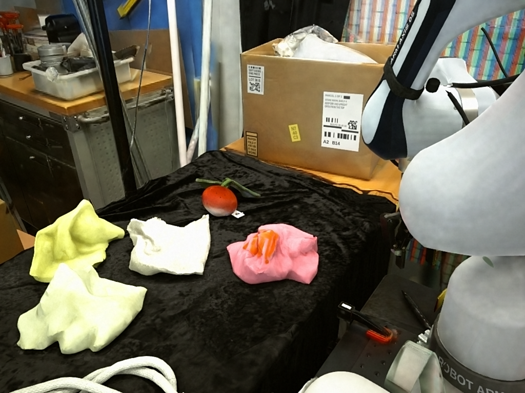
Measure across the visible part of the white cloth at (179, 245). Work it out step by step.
True size ≈ 15.6 cm
Edges: (133, 248), (210, 244)
Size in the image = √((210 - 133)² + (248 - 244)²) = 77 px
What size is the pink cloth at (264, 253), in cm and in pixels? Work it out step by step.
True size ≈ 17.6 cm
Edges: (229, 253), (317, 253)
Size in the image = 317 - 229 = 88 px
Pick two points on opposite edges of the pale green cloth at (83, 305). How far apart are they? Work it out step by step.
True size ≈ 14.6 cm
Edges: (63, 353), (97, 272)
Size in the image = √((97 - 63)² + (353 - 272)²) = 88 px
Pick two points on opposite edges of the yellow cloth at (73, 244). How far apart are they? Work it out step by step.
True size ≈ 17.9 cm
Edges: (30, 275), (107, 221)
Size in the image = √((107 - 30)² + (275 - 221)²) = 94 px
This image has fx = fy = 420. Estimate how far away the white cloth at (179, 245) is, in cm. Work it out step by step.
Distance = focal length · true size / size in the image = 420 · 15.6 / 77 = 85.1 cm
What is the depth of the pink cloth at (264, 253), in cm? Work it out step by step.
Distance = focal length · true size / size in the image = 420 · 17.6 / 88 = 84.0 cm
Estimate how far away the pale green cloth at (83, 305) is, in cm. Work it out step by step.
Distance = focal length · true size / size in the image = 420 · 14.6 / 88 = 69.7 cm
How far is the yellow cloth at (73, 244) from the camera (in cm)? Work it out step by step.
Distance = focal length · true size / size in the image = 420 · 17.9 / 94 = 80.0 cm
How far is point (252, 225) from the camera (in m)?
0.957
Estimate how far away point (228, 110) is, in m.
1.897
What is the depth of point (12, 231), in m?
1.232
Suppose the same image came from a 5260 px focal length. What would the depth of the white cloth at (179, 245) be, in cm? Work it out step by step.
Distance = focal length · true size / size in the image = 5260 · 15.6 / 77 = 1065.7 cm
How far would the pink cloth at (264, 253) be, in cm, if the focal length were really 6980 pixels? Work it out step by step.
Distance = focal length · true size / size in the image = 6980 · 17.6 / 88 = 1396.0 cm
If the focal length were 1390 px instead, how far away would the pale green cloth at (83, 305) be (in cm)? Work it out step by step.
Distance = focal length · true size / size in the image = 1390 · 14.6 / 88 = 230.6 cm
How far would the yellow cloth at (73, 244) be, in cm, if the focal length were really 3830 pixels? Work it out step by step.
Distance = focal length · true size / size in the image = 3830 · 17.9 / 94 = 729.3 cm
